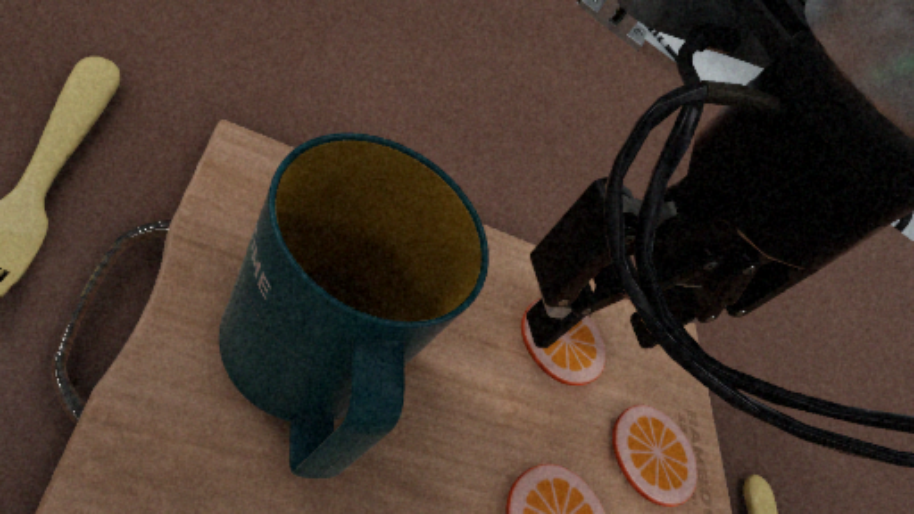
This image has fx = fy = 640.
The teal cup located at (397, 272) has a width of 6.9 cm.
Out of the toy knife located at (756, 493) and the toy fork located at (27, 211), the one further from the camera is the toy knife.
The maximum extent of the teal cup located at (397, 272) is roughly 12.0 cm.
